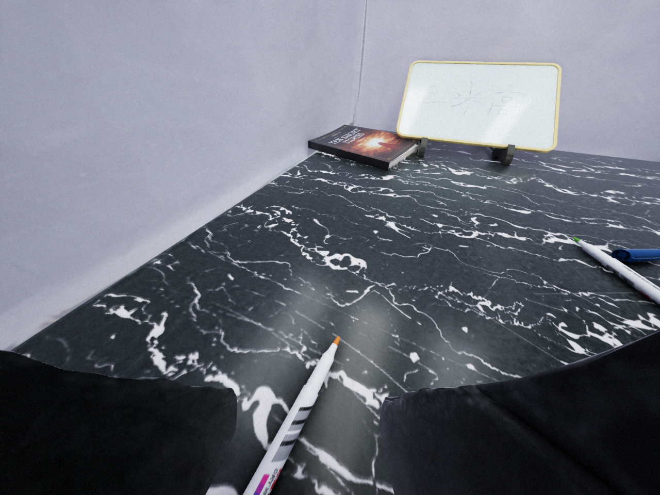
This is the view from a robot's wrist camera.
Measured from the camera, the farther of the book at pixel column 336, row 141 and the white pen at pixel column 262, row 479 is the book.
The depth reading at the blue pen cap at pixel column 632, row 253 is 19.4 centimeters.
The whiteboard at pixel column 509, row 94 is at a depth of 41.4 centimeters.
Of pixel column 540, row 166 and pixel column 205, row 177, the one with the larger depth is pixel column 540, row 166.
